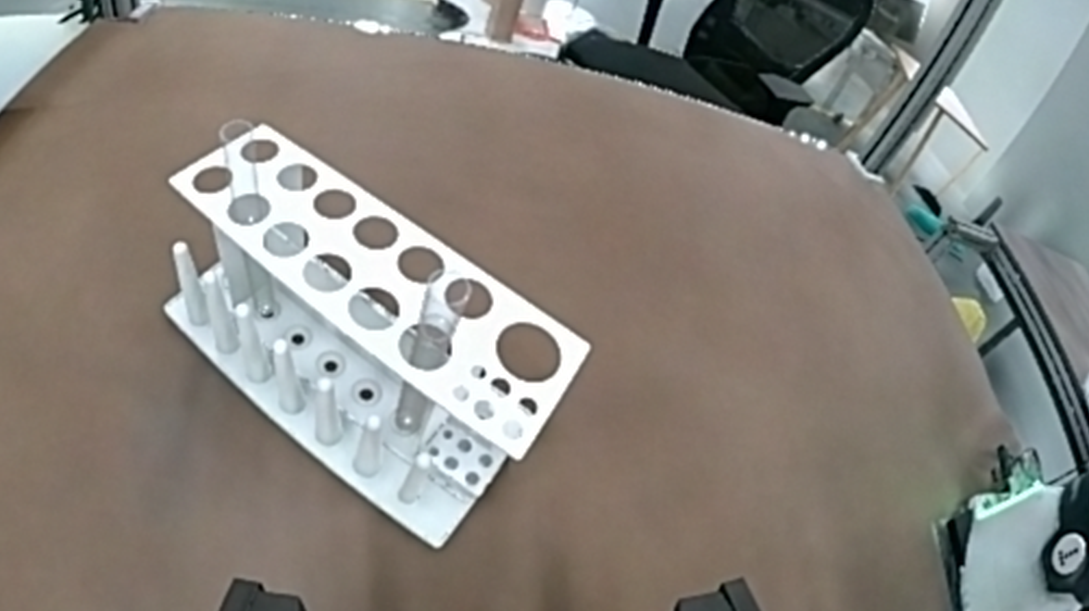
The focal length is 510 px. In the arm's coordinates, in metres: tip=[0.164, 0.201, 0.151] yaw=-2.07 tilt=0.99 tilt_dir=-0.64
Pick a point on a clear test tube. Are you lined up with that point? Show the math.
Clear test tube: at (448, 285)
Where the gripper would land if lowered vertically: (407, 603)
Offset right in the image: about -0.005 m, ignoring height (the point only appears right of the landing spot because of the viewpoint)
Offset up in the image: about 0.103 m
Image right, in the arm's axes = (cos(yaw), sin(yaw)) = (cos(-2.07), sin(-2.07)) = (-0.479, -0.878)
Image up, in the arm's axes = (-sin(yaw), cos(yaw)) = (0.878, -0.479)
Move = offset right * image right + offset up * image up = -0.005 * (-0.479, -0.878) + 0.103 * (0.878, -0.479) = (0.093, -0.045) m
Goal = tip + move = (0.164, 0.201) + (0.093, -0.045) = (0.257, 0.156) m
Distance to move = sqrt(0.093^2 + (-0.045)^2) = 0.103 m
Lined up (within 0.02 m)? 0.103 >= 0.02, so no
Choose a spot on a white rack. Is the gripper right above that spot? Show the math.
White rack: at (455, 453)
Where the gripper would land if lowered vertically: (407, 603)
Offset right in the image: about 0.021 m
Offset up in the image: about 0.084 m
Image right, in the arm's axes = (cos(yaw), sin(yaw)) = (cos(-2.07), sin(-2.07)) = (-0.479, -0.878)
Image up, in the arm's axes = (-sin(yaw), cos(yaw)) = (0.878, -0.479)
Move = offset right * image right + offset up * image up = 0.021 * (-0.479, -0.878) + 0.084 * (0.878, -0.479) = (0.064, -0.059) m
Goal = tip + move = (0.164, 0.201) + (0.064, -0.059) = (0.228, 0.142) m
Distance to move = sqrt(0.064^2 + (-0.059)^2) = 0.087 m
Lined up (within 0.02 m)? 0.087 >= 0.02, so no
